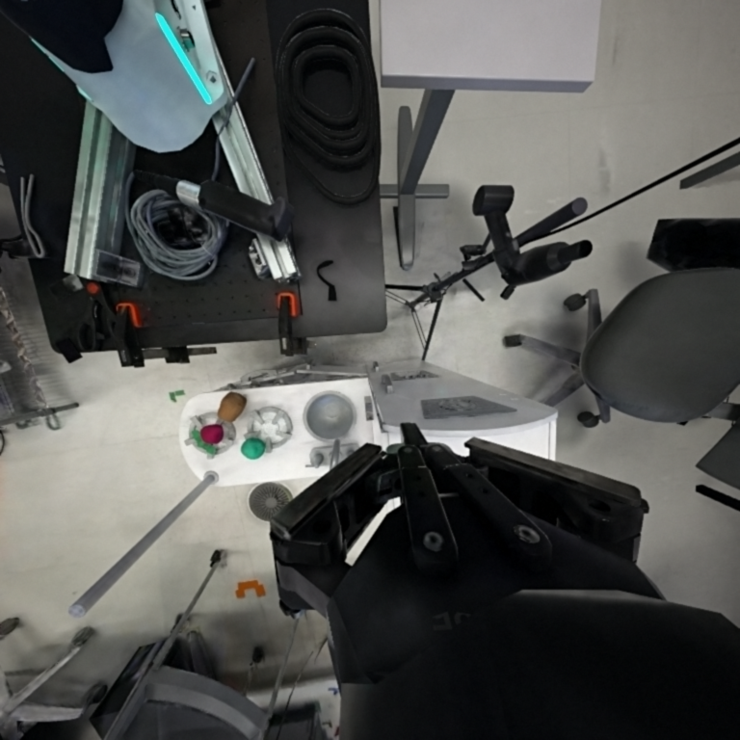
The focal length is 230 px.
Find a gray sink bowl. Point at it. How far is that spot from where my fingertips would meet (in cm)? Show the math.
Where the fingertips would meet: at (409, 437), depth ~ 16.7 cm
Gray sink bowl: at (327, 407), depth ~ 77.2 cm
Forward = object depth - fingertip depth = 77.2 - 16.7 = 60.5 cm
Right of the fingertips ~ -17.0 cm
Down from the fingertips ~ 7.6 cm
Distance = sqrt(forward**2 + right**2 + down**2) = sqrt(60.5**2 + (-17.0)**2 + 7.6**2) = 63.3 cm
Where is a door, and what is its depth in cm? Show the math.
Position in the image: (436, 411)
Edge pixels: (375, 402), (538, 402)
Apparent size = 538 - 375 = 163 px
True size ~ 26.6 cm
Distance = focal length * true size / apparent size = 230 * 26.6 / 163 = 37.5 cm
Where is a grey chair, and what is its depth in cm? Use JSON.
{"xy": [630, 372], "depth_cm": 70.1}
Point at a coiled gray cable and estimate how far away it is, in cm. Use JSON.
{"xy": [142, 212], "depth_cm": 35.7}
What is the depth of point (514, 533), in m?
0.065
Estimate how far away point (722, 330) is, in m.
0.698
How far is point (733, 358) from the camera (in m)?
0.714
